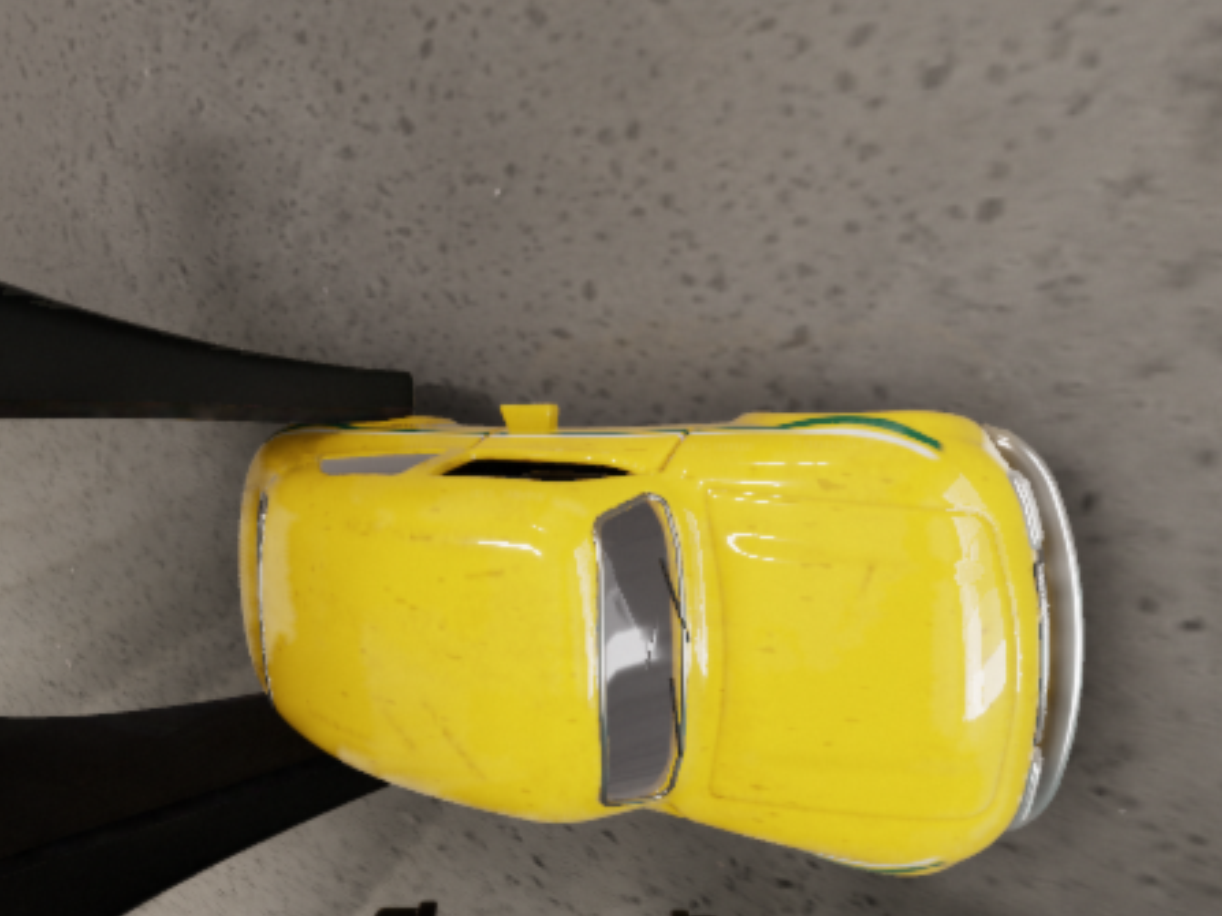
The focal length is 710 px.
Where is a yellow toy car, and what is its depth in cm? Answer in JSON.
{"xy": [455, 613], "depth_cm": 6.5}
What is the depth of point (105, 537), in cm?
18.9
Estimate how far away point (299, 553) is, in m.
0.077
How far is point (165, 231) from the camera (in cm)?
13.5
